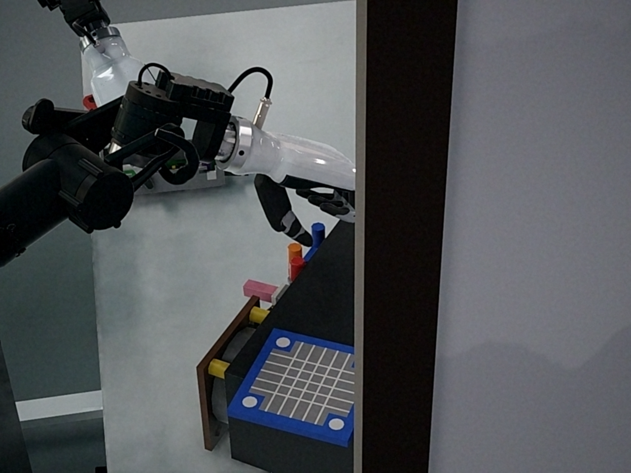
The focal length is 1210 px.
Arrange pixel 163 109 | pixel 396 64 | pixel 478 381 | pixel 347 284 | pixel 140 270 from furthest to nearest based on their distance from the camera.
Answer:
1. pixel 140 270
2. pixel 347 284
3. pixel 163 109
4. pixel 478 381
5. pixel 396 64

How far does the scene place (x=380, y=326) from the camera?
0.635 m

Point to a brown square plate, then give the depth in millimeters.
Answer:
(242,321), 1212 millimeters

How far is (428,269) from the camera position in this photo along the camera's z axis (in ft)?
2.019

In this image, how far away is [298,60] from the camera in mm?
1856

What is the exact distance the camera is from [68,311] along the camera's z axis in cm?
269.1

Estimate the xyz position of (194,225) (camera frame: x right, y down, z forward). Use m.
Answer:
(-0.154, -0.014, 1.534)

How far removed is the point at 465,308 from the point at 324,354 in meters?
0.508

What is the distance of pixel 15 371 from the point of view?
100.14 inches

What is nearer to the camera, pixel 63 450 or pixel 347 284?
pixel 347 284

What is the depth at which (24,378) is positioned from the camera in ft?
8.287

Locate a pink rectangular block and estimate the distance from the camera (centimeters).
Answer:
(255, 288), 128.1 centimeters

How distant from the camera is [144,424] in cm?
126.5

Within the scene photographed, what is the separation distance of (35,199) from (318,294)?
0.327m

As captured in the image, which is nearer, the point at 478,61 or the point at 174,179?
the point at 478,61

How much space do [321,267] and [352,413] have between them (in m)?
0.220

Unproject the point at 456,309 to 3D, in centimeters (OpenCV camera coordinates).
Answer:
(7.6, 4.0, 65.5)

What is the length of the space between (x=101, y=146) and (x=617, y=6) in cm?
65.9

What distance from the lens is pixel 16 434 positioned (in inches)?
70.74

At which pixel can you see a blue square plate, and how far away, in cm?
[312, 370], 113.7 cm
